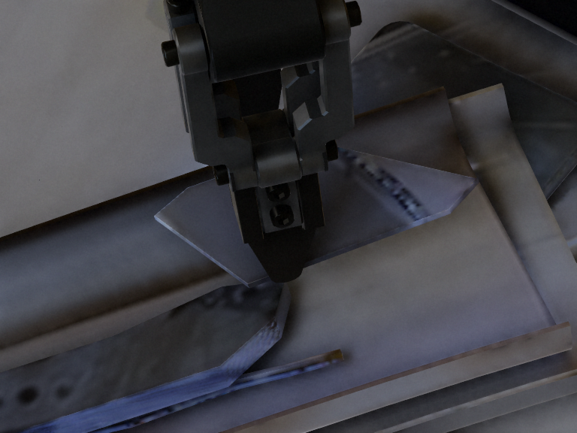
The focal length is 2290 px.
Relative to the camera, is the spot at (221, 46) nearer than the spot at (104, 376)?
yes
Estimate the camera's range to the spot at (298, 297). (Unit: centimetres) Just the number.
62.2
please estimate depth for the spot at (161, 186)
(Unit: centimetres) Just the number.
62.0
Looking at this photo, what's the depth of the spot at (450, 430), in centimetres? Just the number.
58.8
